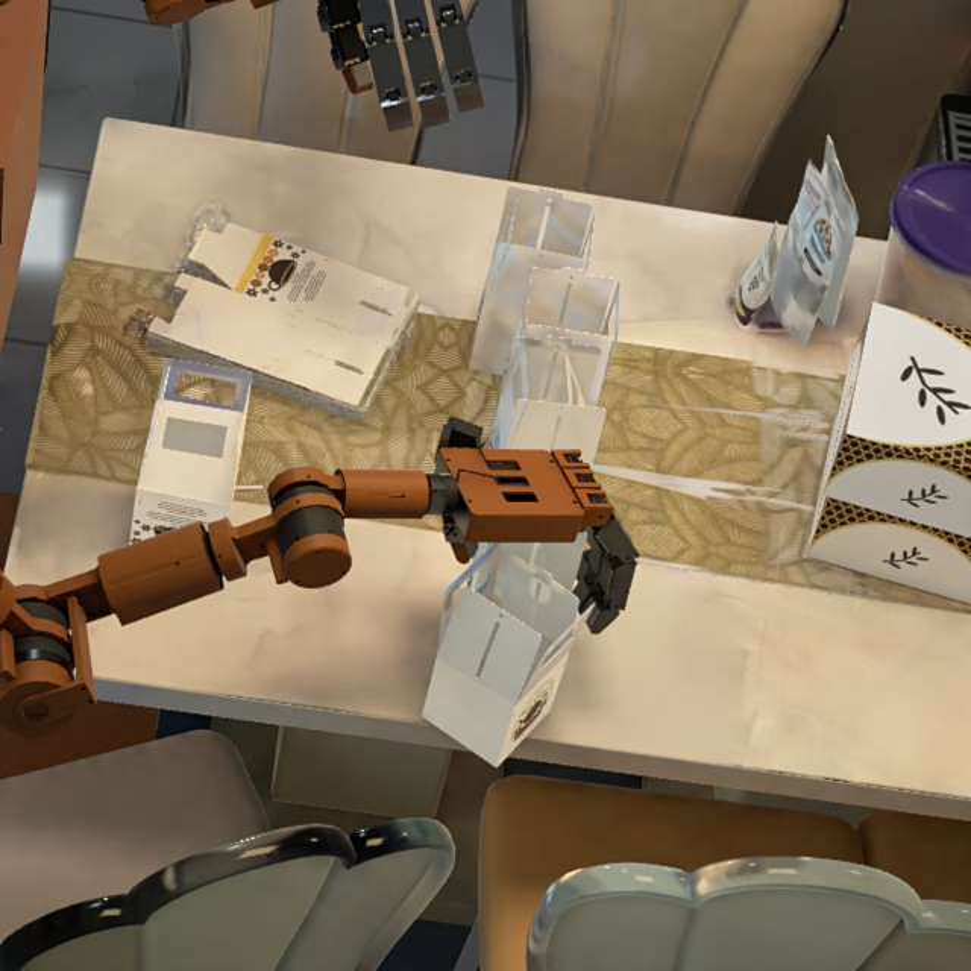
Query: What is the distance between the camera and the white gift box at [184, 431] (cm)? No need to be exact. Say it as you would aloud.
Result: Three hundred one centimetres.
Query: The flat white box at [279, 320]: how wide (cm)? No need to be exact. Say it as you would aloud.
Result: Twenty-seven centimetres.
Query: Say the depth of the flat white box at [279, 320]. Report lengths in cm. No need to be exact. Say it as you would aloud.
Result: Three hundred twenty-three centimetres.
